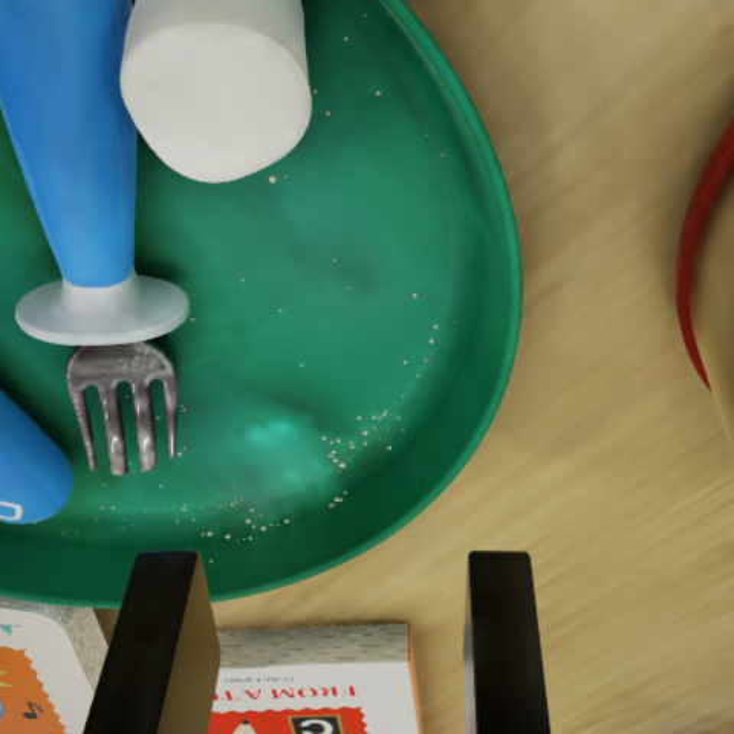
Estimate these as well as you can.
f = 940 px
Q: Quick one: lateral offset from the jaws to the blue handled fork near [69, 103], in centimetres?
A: 4.5 cm to the left
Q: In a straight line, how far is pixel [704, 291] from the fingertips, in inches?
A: 3.6 in
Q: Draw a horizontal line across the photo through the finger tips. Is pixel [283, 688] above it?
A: no
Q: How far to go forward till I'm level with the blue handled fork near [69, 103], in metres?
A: 0.067 m
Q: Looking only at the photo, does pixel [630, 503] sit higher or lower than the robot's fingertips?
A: higher
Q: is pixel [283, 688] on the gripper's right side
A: no
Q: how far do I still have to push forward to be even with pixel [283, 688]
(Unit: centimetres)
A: 9.0 cm
